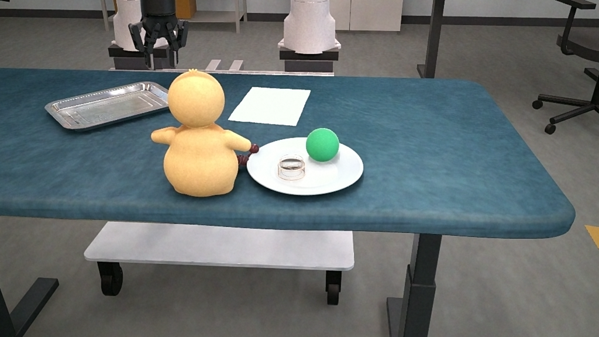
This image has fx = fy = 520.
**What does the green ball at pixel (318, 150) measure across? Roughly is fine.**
roughly 6 centimeters

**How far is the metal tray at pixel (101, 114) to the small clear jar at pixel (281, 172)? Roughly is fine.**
roughly 49 centimeters

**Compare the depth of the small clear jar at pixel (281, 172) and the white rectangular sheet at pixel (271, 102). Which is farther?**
the white rectangular sheet

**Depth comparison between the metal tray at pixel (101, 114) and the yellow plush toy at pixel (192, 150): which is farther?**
the metal tray

